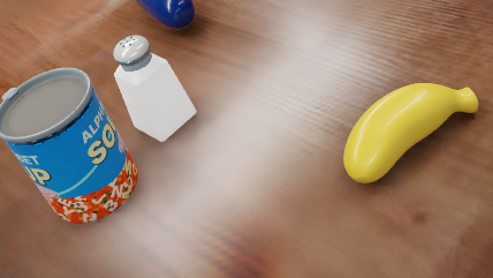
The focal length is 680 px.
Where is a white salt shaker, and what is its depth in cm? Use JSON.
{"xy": [148, 98], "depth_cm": 47.7}
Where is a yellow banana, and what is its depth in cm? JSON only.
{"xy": [374, 145], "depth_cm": 38.9}
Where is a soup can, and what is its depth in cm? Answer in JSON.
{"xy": [47, 117], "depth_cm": 42.6}
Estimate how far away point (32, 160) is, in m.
0.423
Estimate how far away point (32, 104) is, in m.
0.443
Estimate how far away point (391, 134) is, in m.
0.391
